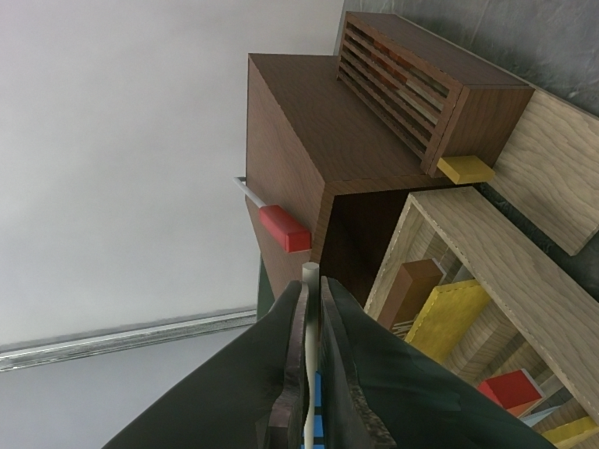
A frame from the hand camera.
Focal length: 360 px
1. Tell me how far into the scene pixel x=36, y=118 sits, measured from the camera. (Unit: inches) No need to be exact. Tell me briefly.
The camera is separated from pixel x=36, y=118 by 17 inches.
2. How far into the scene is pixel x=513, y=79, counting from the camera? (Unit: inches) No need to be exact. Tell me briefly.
From where the picture was taken, pixel x=513, y=79 is about 8 inches away.
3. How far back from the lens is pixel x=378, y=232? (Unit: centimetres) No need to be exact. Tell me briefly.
Pixel x=378, y=232 has a depth from the camera of 36 centimetres.
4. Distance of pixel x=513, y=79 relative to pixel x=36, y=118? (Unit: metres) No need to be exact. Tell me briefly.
The direct distance between pixel x=36, y=118 and pixel x=513, y=79 works out to 0.51 metres.
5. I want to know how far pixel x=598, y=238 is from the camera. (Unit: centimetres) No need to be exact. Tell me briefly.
The z-distance from the camera to pixel x=598, y=238 is 17 centimetres.
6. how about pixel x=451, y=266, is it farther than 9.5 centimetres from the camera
Yep.
